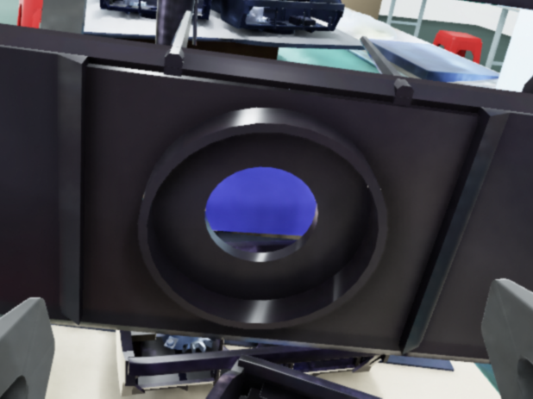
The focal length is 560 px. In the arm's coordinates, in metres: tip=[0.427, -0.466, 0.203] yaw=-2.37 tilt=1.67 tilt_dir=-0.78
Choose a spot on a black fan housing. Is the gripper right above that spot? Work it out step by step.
Black fan housing: pixel (435, 203)
Where the gripper would land: below the image
Gap right in the image ≈ 0.043 m
Gap up in the image ≈ 0.032 m
Image right, in the arm's axes = (cos(yaw), sin(yaw)) = (cos(-2.37), sin(-2.37)) = (-0.717, -0.697)
Image up, in the arm's axes = (-sin(yaw), cos(yaw)) = (0.697, -0.717)
Move = gap right * image right + gap up * image up = 0.043 * (-0.717, -0.697) + 0.032 * (0.697, -0.717) = (-0.009, -0.053) m
Target = tip + move = (0.427, -0.466) + (-0.009, -0.053) = (0.418, -0.519) m
Length of the move = sqrt((-0.009)^2 + (-0.053)^2) = 0.054 m
Lined up (within 0.02 m)? 0.054 >= 0.02, so no
